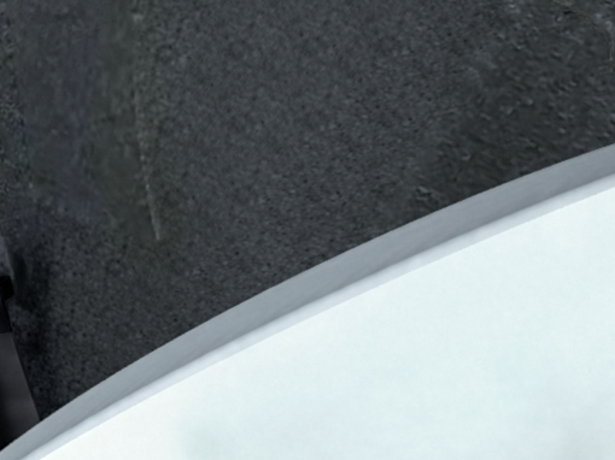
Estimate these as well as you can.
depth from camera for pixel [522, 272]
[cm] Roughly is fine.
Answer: 11 cm.
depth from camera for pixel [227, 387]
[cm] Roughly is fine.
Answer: 11 cm.
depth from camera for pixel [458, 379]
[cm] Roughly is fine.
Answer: 11 cm.
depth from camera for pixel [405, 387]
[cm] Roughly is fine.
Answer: 11 cm.
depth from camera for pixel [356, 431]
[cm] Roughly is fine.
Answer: 11 cm.
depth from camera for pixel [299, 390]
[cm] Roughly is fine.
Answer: 11 cm.
